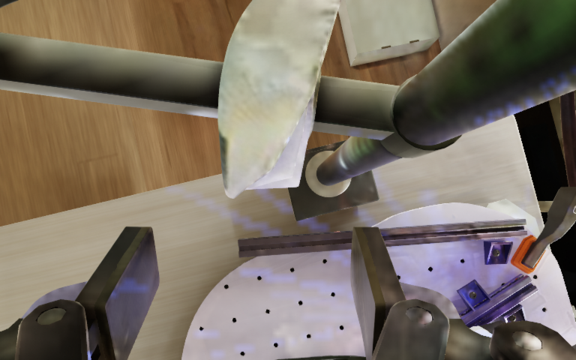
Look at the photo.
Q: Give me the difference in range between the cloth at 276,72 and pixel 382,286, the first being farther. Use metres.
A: 0.066 metres
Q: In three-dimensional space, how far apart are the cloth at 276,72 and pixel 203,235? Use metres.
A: 0.380 metres
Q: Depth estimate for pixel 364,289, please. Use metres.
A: 0.110 metres
